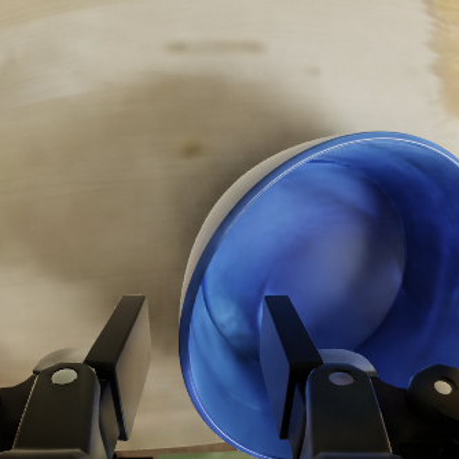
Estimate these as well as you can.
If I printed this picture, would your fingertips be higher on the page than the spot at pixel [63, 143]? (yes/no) No.
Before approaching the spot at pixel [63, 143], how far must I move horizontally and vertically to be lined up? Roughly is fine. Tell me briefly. Just 5 cm to the left and 6 cm up.
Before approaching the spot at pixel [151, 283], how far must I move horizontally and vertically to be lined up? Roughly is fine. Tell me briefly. Just 2 cm to the left and 0 cm up.
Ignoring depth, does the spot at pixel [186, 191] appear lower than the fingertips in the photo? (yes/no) No.
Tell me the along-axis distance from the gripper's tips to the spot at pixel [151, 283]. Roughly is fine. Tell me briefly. 3 cm or so.
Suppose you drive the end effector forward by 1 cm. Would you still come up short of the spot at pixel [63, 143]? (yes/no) yes
